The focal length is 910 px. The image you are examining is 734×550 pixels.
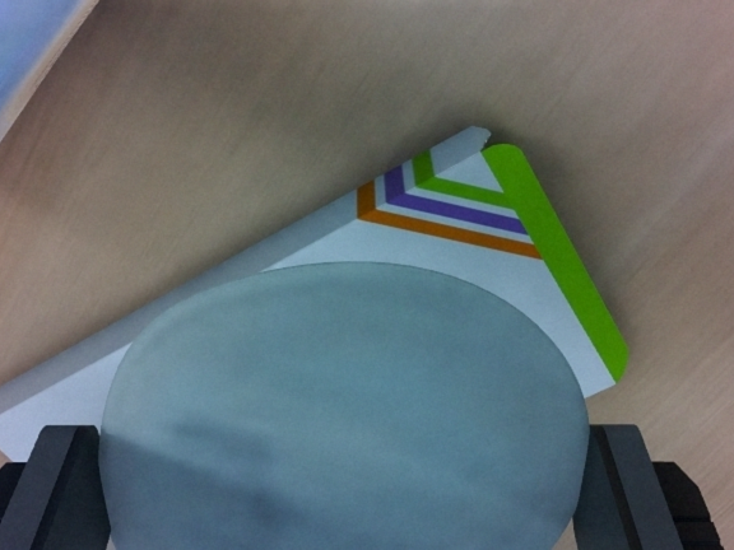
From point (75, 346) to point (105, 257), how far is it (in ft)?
0.132

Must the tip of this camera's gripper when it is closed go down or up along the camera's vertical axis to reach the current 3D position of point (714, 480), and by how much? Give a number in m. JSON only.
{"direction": "down", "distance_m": 0.060}

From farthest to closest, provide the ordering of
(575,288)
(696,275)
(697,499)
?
(696,275) > (575,288) > (697,499)

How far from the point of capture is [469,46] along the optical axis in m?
0.295

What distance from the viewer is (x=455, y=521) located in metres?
0.142

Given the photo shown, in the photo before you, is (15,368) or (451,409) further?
(15,368)

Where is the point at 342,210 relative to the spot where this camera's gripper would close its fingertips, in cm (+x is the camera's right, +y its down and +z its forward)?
(-0.5, -5.1, 17.0)

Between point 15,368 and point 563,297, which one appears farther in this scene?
point 15,368

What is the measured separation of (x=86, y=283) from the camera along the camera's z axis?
0.339 metres

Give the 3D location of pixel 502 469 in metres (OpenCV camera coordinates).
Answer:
(0.020, 0.029, 0.136)

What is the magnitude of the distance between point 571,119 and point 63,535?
9.26 inches

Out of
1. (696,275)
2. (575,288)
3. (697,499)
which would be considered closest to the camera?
(697,499)

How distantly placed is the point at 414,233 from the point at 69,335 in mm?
144

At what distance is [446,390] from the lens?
128 mm

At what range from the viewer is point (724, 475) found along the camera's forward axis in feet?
1.294

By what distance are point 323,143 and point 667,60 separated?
0.117m

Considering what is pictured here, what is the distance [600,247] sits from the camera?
0.335 metres

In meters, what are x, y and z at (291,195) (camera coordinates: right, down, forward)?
(-0.027, -0.028, 0.322)

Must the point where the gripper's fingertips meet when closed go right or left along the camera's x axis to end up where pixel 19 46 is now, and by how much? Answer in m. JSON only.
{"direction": "left", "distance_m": 0.070}

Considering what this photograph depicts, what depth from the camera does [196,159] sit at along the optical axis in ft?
1.031

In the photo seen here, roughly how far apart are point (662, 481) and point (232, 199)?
8.71 inches

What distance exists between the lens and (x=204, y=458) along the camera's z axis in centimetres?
13.5

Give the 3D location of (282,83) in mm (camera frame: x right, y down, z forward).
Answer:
(-28, -63, 301)

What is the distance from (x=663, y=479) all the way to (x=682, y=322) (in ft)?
0.784

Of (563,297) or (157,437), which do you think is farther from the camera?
(563,297)

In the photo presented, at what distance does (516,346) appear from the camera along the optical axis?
0.406 ft

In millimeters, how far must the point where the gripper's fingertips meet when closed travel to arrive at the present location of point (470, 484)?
20
